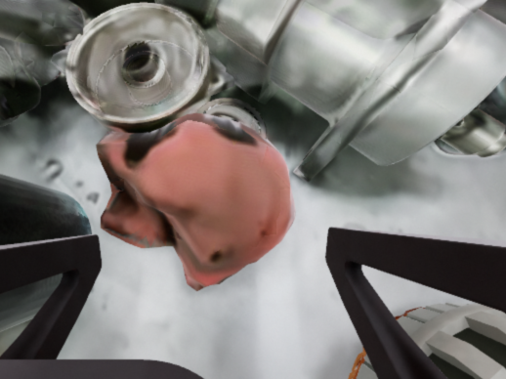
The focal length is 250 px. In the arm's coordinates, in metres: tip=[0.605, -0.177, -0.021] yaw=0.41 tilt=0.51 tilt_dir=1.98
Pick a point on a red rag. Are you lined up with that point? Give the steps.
Red rag: pixel (215, 230)
Going straight down, the gripper lands at: (214, 247)
Offset right in the picture ≈ 0.001 m
Offset up in the picture ≈ 0.007 m
Picture right, in the arm's axes = (cos(yaw), sin(yaw)) = (cos(0.41), sin(0.41)) = (0.917, 0.399)
Picture up, in the arm's axes = (-sin(yaw), cos(yaw)) = (-0.399, 0.917)
Move = offset right · picture right + offset up · picture up = 0.001 · (0.917, 0.399) + 0.007 · (-0.399, 0.917) = (-0.002, 0.007) m
Target = tip + move = (0.605, -0.177) + (-0.002, 0.007) = (0.603, -0.170) m
Length of the move = √((-0.002)² + 0.007²) = 0.007 m
Lined up (within 0.02 m)? 0.007 < 0.02, so yes
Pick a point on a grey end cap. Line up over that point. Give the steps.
Grey end cap: pixel (166, 51)
Going straight down, the gripper lands at: (214, 247)
Offset right in the picture ≈ -0.038 m
Offset up in the picture ≈ 0.139 m
Picture right, in the arm's axes = (cos(yaw), sin(yaw)) = (cos(0.41), sin(0.41)) = (0.917, 0.399)
Picture up, in the arm's axes = (-sin(yaw), cos(yaw)) = (-0.399, 0.917)
Move = offset right · picture right + offset up · picture up = -0.038 · (0.917, 0.399) + 0.139 · (-0.399, 0.917) = (-0.090, 0.112) m
Target = tip + move = (0.605, -0.177) + (-0.090, 0.112) = (0.515, -0.065) m
Length of the move = √((-0.090)² + 0.112²) = 0.144 m
Lined up to begin with (within 0.02 m)? 0.144 ≥ 0.02, so no
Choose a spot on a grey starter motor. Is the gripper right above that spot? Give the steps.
Grey starter motor: pixel (339, 7)
Going straight down, the gripper lands at: (214, 247)
Offset right in the picture ≈ 0.054 m
Offset up in the picture ≈ 0.099 m
Picture right, in the arm's axes = (cos(yaw), sin(yaw)) = (cos(0.41), sin(0.41)) = (0.917, 0.399)
Picture up, in the arm's axes = (-sin(yaw), cos(yaw)) = (-0.399, 0.917)
Move = offset right · picture right + offset up · picture up = 0.054 · (0.917, 0.399) + 0.099 · (-0.399, 0.917) = (0.010, 0.112) m
Target = tip + move = (0.605, -0.177) + (0.010, 0.112) = (0.615, -0.065) m
Length of the move = √(0.010² + 0.112²) = 0.112 m
Lined up (within 0.02 m)? 0.112 ≥ 0.02, so no
